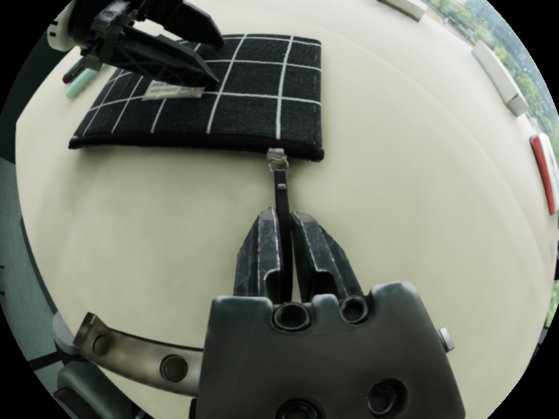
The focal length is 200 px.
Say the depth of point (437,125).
13.8 cm.
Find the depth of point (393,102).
13.8 cm.
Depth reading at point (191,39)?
11.1 cm.
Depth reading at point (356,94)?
13.7 cm.
